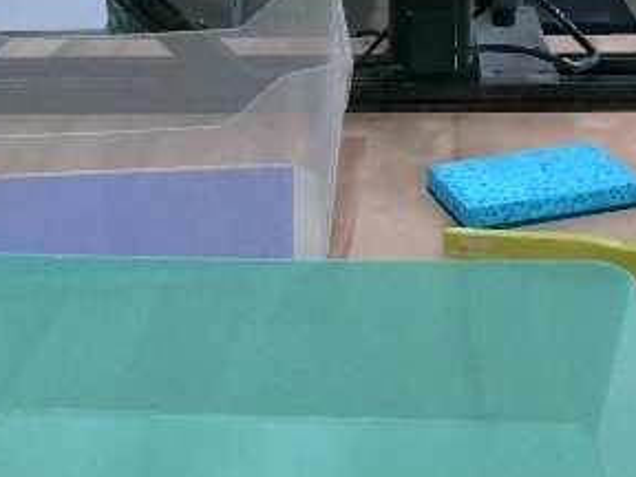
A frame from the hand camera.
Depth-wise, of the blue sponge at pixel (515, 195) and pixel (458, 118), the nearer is the blue sponge at pixel (515, 195).
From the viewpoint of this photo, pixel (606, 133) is 69.1 centimeters away.
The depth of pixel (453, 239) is 54.2 centimeters.
